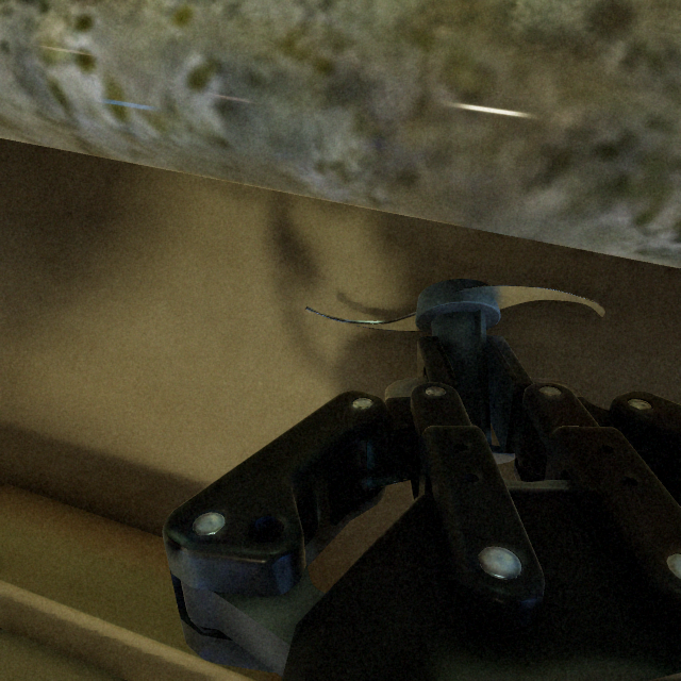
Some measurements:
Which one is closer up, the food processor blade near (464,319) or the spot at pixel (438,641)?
The spot at pixel (438,641)
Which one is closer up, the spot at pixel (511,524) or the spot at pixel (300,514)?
The spot at pixel (511,524)
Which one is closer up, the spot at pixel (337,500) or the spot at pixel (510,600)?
The spot at pixel (510,600)
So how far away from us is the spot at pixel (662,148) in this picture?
Approx. 65 mm
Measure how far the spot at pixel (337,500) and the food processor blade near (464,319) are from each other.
Approx. 74 mm
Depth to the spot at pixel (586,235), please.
Approx. 82 mm
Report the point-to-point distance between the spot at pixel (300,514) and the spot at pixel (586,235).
Approx. 79 mm
